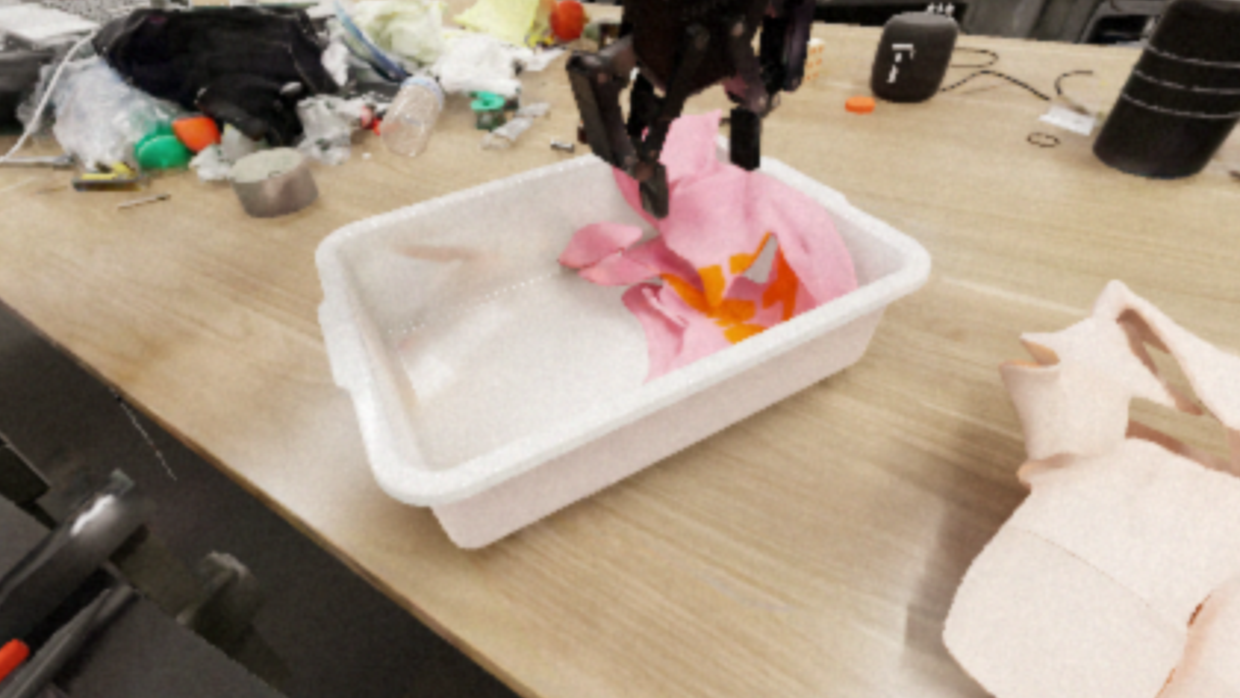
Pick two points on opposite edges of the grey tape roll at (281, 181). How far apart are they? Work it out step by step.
Real size ≈ 7.9 cm
Opposite edges: (239, 197), (308, 169)
Size in the image = √((308 − 239)² + (197 − 169)²) = 74 px
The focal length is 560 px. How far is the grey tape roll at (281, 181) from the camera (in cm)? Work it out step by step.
Distance = focal length × real size / size in the image = 560 × 7.9 / 74 = 59.8 cm
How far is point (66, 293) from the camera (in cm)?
55.0
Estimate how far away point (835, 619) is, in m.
0.29
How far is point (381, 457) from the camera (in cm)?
26.4
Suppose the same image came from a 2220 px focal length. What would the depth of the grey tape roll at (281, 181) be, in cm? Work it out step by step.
Distance = focal length × real size / size in the image = 2220 × 7.9 / 74 = 237.0 cm
